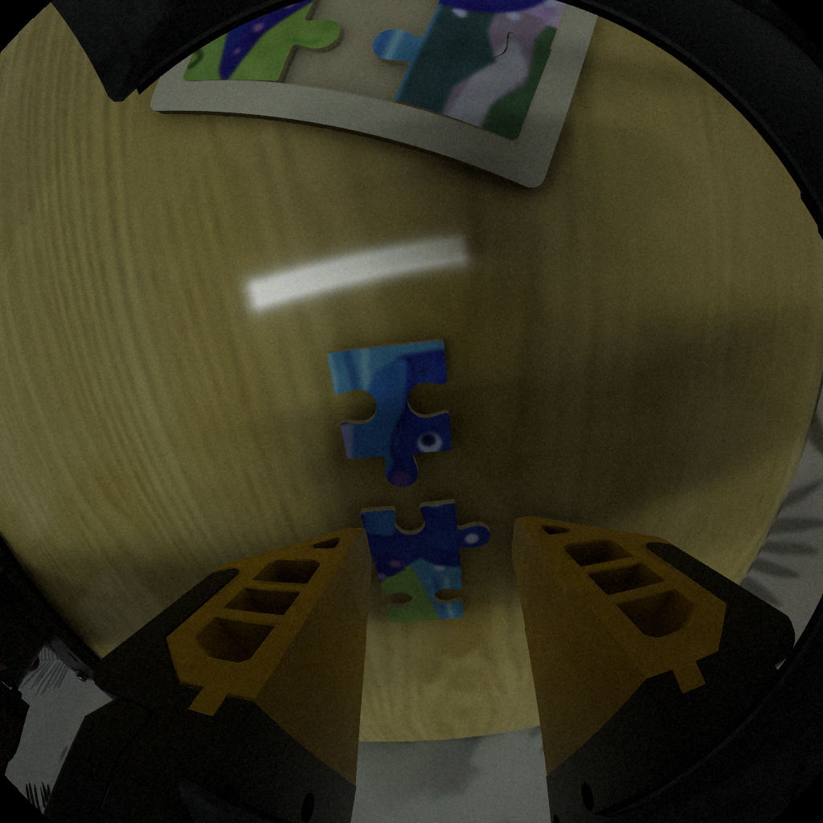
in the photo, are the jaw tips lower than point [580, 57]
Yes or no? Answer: Yes.
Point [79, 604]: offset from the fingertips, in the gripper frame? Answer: It's 0.225 m to the left, 0.110 m down and 0.012 m forward.
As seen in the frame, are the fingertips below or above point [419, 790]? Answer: The fingertips appear above point [419, 790] in the frame.
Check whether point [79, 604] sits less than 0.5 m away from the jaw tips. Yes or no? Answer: Yes.
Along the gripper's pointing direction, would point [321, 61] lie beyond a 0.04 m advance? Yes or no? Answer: No.
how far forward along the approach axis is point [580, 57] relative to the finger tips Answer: 0.014 m from the fingertips.
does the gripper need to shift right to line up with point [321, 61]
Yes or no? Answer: No.
